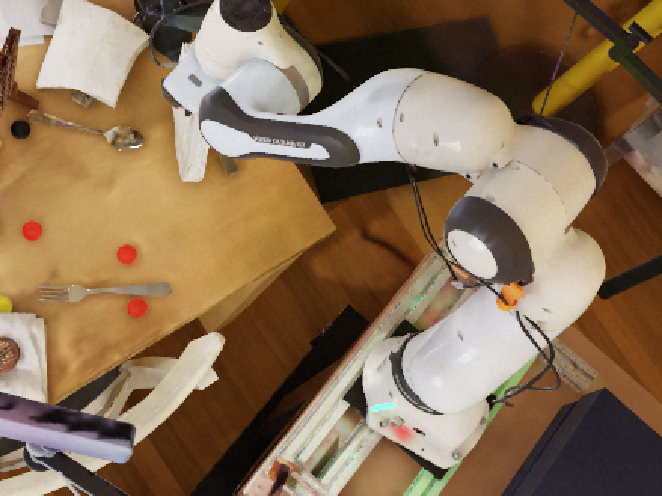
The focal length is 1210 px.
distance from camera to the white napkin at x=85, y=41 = 1.93 meters
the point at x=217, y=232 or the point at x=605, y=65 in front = The point at x=217, y=232
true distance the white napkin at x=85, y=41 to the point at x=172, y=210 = 0.31 meters
